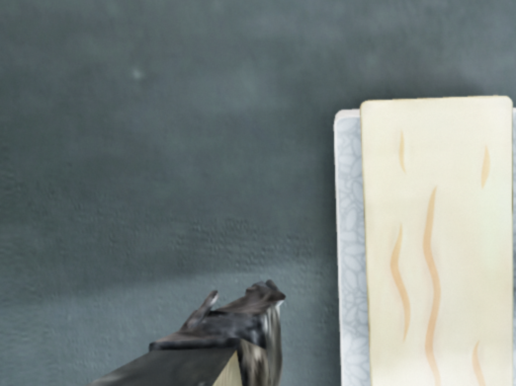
Q1. The point at [213, 262] sits on which side of the fingers, left or right?
A1. left

Q2. Tell me how much farther the gripper must advance to line up with the yellow block at [407, 165].
A2. ~0.8 cm

Q3. am I lined up on the yellow block at [407, 165] to within 4 cm
True or false?
A3. true

Q4. What is the forward (approach-axis) distance from the jaw tips to the point at [213, 262]?
A4. ~3.0 cm

